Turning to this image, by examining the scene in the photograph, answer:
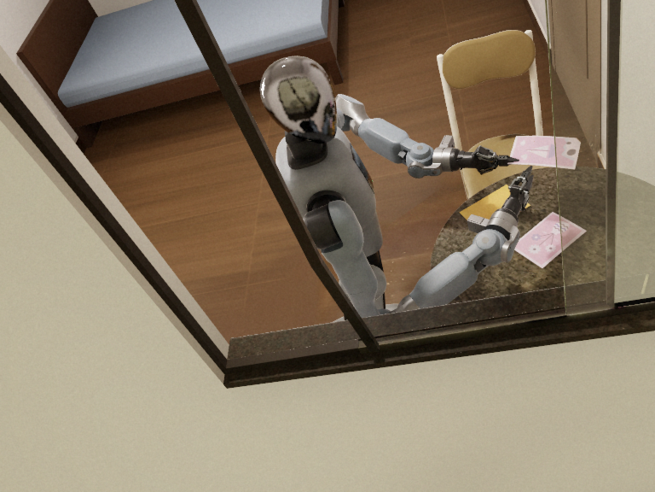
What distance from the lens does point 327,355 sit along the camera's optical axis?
4.849ft

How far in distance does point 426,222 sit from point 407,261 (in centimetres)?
25.3

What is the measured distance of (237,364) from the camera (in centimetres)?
152.8

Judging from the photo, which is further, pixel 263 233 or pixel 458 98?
pixel 458 98

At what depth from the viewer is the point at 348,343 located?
146.8 cm

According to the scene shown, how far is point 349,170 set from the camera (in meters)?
1.659

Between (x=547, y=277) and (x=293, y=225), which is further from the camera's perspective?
(x=547, y=277)

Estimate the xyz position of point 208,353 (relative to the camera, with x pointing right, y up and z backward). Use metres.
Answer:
(-0.272, -0.245, -1.480)

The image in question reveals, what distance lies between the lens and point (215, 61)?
89.7cm

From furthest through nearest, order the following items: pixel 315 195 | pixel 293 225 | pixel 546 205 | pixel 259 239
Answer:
pixel 259 239, pixel 546 205, pixel 315 195, pixel 293 225

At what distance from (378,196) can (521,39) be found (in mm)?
1194

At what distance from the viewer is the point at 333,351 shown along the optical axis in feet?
4.815

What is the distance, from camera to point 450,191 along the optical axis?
3279mm

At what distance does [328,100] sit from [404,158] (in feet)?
1.851

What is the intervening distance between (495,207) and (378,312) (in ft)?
2.067

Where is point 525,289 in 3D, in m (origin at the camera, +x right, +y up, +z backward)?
(0.575, -0.127, -1.877)

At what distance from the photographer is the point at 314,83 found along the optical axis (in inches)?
59.60
